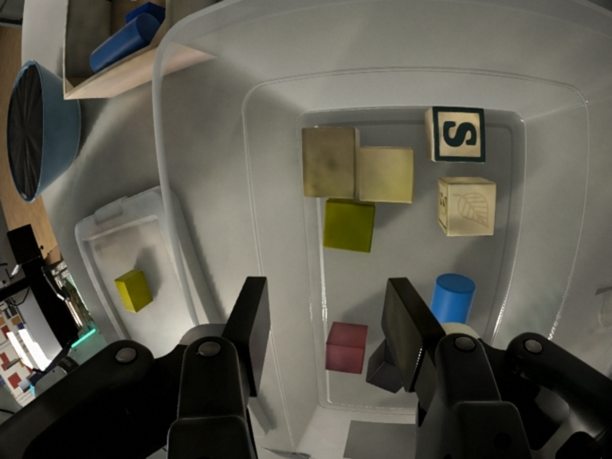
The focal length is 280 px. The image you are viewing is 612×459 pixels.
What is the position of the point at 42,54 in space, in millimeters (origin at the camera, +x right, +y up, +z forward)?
(-425, 282, 238)

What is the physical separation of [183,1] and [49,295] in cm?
93.6

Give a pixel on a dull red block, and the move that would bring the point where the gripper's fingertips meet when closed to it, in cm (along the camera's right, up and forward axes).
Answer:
(352,353), offset (2.5, -6.3, 8.4)

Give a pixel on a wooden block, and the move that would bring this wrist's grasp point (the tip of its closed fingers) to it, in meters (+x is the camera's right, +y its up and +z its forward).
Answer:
(322, 162), offset (0.001, 0.062, 0.050)

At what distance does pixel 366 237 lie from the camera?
0.158m

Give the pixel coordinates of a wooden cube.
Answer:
(377,170)

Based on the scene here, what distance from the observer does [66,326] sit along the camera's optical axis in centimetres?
62.0

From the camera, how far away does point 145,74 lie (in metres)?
0.177

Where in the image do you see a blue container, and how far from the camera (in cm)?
(35, 110), 17.9 cm

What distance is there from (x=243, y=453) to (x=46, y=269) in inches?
33.34

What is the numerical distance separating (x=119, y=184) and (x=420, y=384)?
30.4 cm

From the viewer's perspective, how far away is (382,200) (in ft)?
0.485

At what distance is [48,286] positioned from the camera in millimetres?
601

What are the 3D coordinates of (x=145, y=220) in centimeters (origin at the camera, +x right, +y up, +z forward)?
(-15.5, 0.9, 23.9)

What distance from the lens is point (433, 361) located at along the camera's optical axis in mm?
57

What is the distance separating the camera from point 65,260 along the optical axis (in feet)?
1.098

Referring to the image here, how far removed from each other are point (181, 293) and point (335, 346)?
16.2 centimetres

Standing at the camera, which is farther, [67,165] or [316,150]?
[67,165]

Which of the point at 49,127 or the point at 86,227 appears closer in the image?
the point at 49,127

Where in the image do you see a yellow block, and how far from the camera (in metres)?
(134,288), 0.247 metres

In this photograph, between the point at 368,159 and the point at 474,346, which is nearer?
the point at 474,346

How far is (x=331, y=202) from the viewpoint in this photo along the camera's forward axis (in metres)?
0.157
